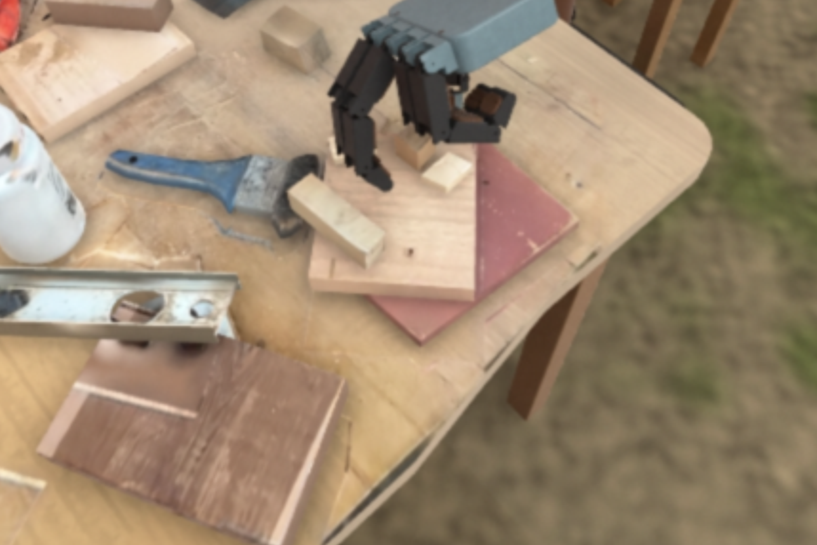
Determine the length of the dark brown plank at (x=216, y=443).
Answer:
19.4 cm
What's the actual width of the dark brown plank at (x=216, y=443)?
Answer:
12.6 cm
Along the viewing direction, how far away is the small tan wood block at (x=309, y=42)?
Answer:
77.2 cm
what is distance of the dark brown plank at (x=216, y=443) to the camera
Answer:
54.6 cm
